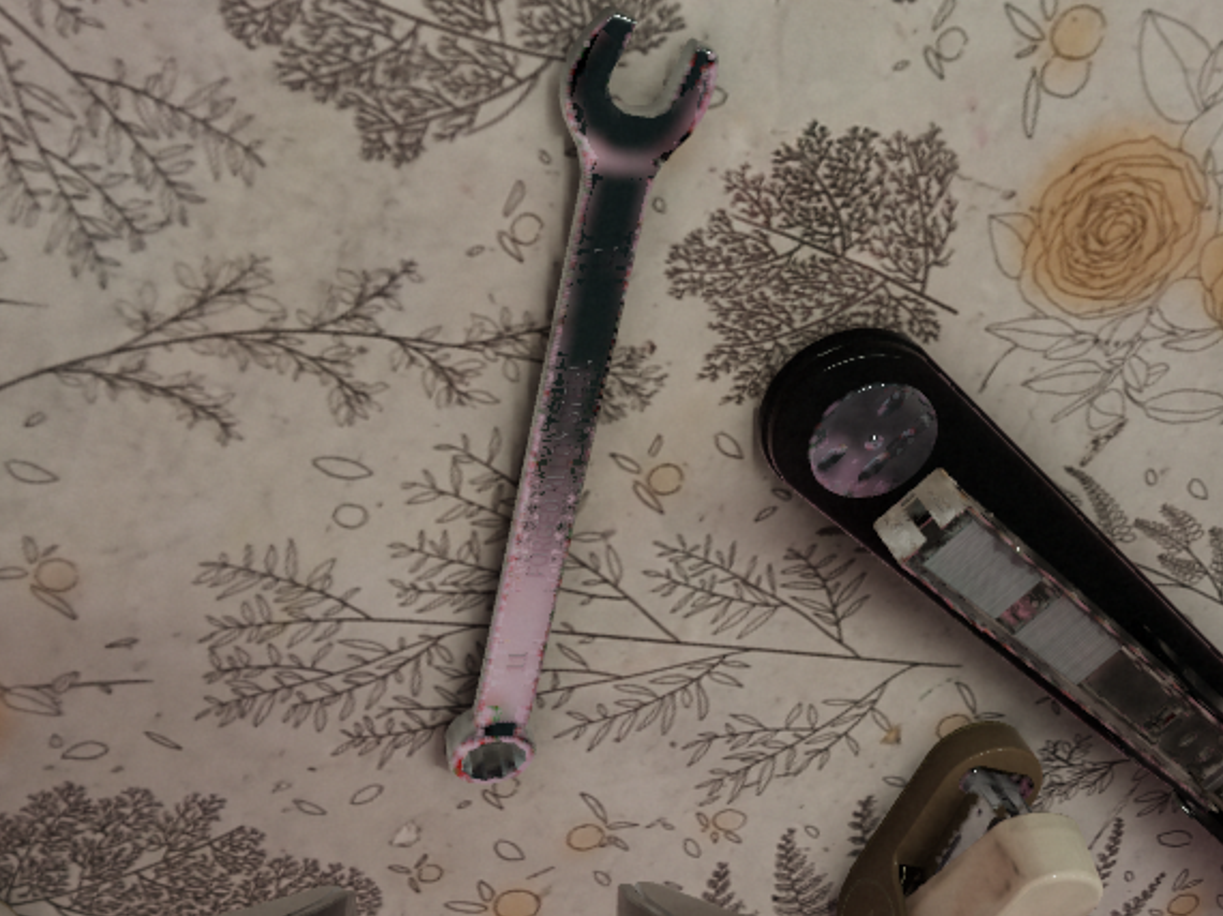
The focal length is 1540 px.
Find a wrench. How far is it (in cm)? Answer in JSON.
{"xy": [619, 151], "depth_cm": 26.5}
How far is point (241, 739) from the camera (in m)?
0.316
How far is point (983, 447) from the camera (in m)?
0.308
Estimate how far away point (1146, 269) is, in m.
0.308
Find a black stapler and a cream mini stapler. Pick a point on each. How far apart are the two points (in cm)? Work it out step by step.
Black stapler: pixel (917, 453), depth ≈ 30.5 cm
Cream mini stapler: pixel (962, 874), depth ≈ 34.0 cm
Gap in the image plane ≈ 9.9 cm
Depth gap = 34.0 - 30.5 = 3.5 cm
Total distance = sqrt(gap in the image plane^2 + depth gap^2) = sqrt(9.9^2 + 3.5^2) = 10.5 cm
